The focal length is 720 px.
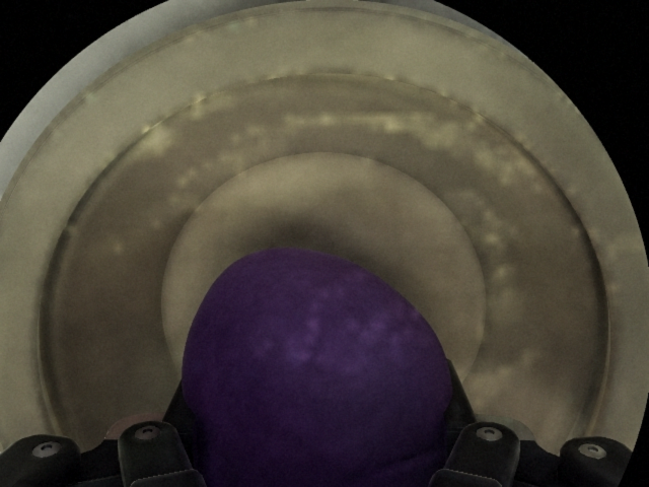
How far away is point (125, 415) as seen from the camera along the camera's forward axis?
0.191 m

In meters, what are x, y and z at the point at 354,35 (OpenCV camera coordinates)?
(0.006, -0.041, 0.143)

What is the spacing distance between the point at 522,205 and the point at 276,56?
2.86 inches

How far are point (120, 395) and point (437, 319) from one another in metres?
0.088

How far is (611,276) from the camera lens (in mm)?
157

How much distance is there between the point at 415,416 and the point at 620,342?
0.052 meters

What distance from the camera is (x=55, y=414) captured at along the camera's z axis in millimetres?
175

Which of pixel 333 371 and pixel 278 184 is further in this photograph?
pixel 278 184

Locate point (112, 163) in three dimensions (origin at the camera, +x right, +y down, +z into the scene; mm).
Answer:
(-48, -18, 161)

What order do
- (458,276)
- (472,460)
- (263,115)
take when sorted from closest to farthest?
(472,460)
(263,115)
(458,276)

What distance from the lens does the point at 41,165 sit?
0.149 meters

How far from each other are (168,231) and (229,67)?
5.9 cm

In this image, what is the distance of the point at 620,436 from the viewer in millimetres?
166

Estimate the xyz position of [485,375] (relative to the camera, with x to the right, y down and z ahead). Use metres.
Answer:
(0.045, 0.037, 0.200)

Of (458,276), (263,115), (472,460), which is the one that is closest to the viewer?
(472,460)

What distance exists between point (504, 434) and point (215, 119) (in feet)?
0.310

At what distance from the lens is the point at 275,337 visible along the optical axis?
145mm

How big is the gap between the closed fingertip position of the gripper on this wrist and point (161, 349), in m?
0.045

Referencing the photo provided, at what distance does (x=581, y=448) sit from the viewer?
5.37 inches

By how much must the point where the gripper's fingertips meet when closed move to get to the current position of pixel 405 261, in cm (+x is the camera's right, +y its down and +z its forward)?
(2.3, -3.3, 0.2)

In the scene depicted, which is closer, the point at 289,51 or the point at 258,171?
the point at 289,51

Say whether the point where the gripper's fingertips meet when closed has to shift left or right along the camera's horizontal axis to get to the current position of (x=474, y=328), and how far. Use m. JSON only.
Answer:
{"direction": "right", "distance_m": 0.043}

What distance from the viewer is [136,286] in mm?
190

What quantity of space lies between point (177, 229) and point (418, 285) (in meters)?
0.067

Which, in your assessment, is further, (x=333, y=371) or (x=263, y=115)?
(x=263, y=115)

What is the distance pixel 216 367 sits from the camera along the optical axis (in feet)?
0.492
